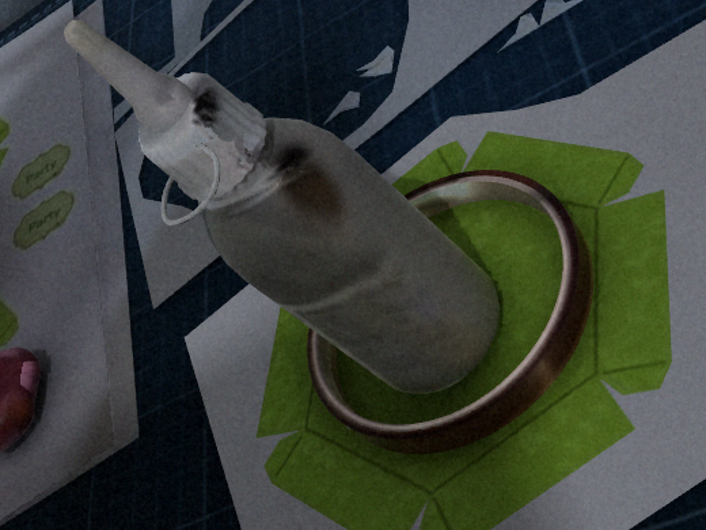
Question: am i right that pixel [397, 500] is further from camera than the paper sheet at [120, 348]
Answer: no

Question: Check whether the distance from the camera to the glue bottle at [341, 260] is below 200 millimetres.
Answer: no

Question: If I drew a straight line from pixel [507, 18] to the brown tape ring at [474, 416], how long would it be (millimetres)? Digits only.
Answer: 156

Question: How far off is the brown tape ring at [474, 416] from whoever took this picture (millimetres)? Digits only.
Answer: 276

